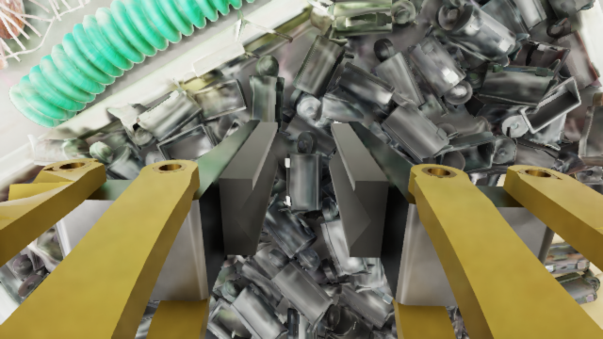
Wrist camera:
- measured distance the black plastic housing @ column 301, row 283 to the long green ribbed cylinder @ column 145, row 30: 5 inches
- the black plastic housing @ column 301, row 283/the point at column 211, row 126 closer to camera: The black plastic housing @ column 301, row 283
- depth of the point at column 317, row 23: 6 inches
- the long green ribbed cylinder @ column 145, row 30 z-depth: 6 inches
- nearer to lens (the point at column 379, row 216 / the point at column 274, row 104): The point at column 379, row 216
